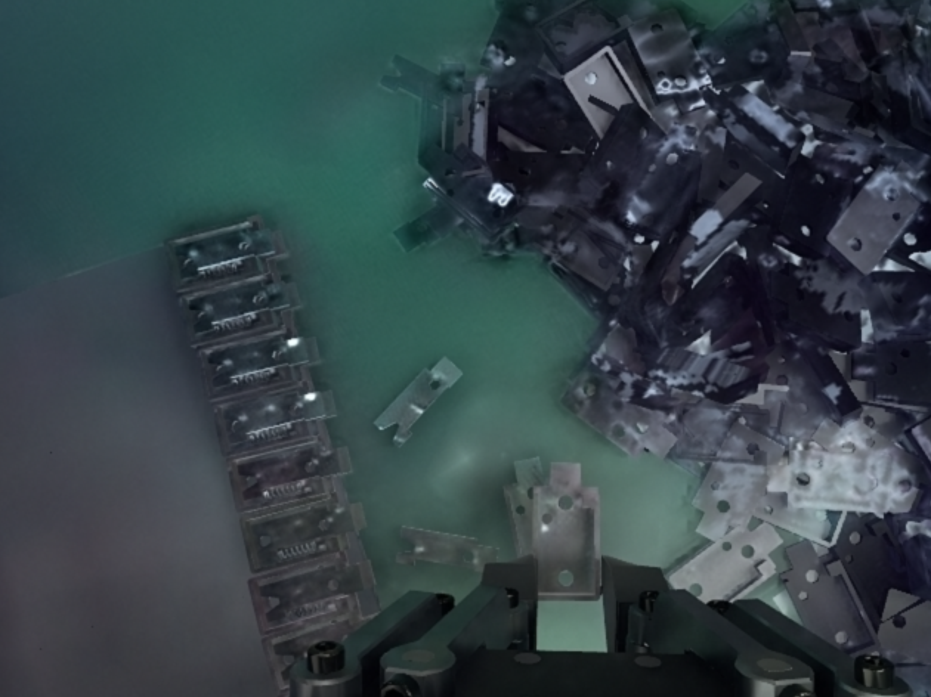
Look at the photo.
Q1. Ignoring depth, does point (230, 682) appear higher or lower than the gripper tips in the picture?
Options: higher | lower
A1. lower

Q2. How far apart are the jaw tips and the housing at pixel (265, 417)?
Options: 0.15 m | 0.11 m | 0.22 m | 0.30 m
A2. 0.11 m

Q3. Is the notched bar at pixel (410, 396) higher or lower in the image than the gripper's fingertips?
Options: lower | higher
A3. higher

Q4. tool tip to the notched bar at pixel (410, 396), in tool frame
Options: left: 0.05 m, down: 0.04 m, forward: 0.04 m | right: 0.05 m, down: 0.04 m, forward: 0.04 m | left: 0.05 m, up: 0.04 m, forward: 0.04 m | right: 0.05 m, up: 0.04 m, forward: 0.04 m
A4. left: 0.05 m, up: 0.04 m, forward: 0.04 m

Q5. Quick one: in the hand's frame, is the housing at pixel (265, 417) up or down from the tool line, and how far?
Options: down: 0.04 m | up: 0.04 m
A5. up: 0.04 m

